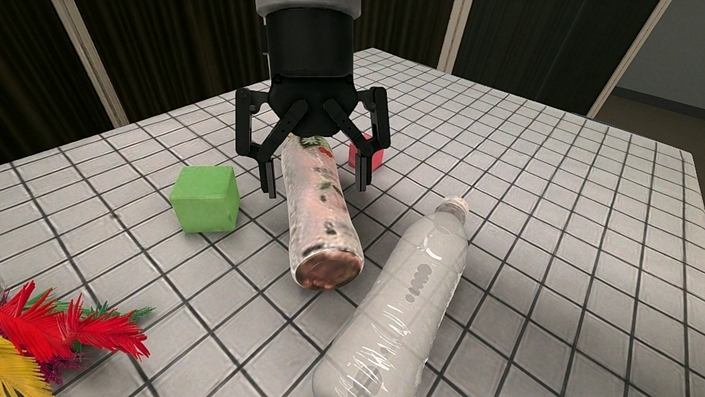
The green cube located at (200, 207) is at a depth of 289 mm.
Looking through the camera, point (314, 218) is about 257 mm away.
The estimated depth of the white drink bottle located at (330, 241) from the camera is 238 mm.
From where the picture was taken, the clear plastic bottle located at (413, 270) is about 228 mm away.
